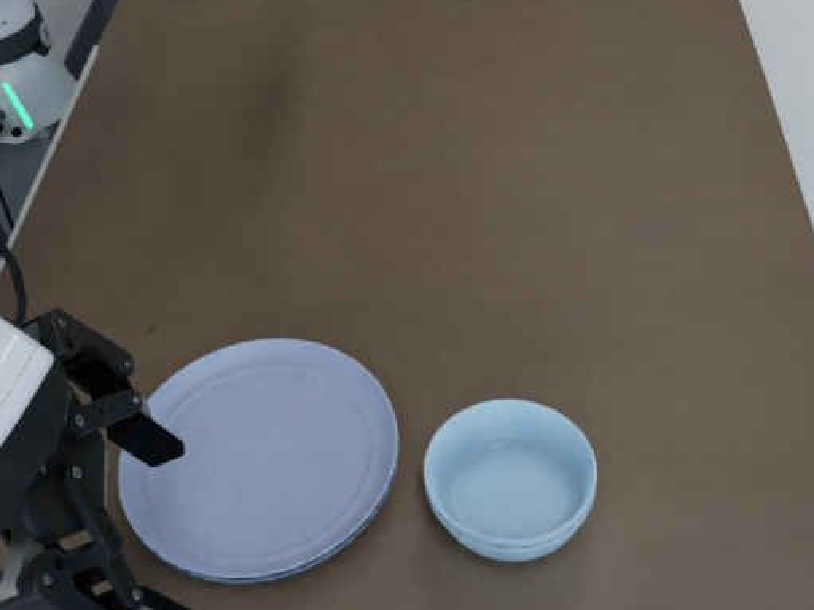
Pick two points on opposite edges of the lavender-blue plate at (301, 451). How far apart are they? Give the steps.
Actual size ~ 22.8 cm
Opposite edges: (130, 522), (386, 393)
Size in pixels = sqrt((386 - 130)**2 + (522 - 393)**2) = 287 px
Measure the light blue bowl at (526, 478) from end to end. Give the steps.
Actual size ~ 12.1 cm
Opposite edges: (423, 473), (597, 473)
Size in pixels = 597 - 423 = 174 px
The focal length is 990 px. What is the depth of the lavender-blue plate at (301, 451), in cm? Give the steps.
Depth = focal length * actual size / size in pixels = 990 * 22.8 / 287 = 78.6 cm
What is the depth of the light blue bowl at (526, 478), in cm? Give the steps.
Depth = focal length * actual size / size in pixels = 990 * 12.1 / 174 = 68.8 cm
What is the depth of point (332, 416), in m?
0.814
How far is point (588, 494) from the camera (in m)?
0.680
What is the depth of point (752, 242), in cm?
87.4
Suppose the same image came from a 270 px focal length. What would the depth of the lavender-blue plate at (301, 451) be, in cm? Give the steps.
Depth = focal length * actual size / size in pixels = 270 * 22.8 / 287 = 21.4 cm
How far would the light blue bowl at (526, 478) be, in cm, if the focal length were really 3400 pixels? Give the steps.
Depth = focal length * actual size / size in pixels = 3400 * 12.1 / 174 = 236.4 cm
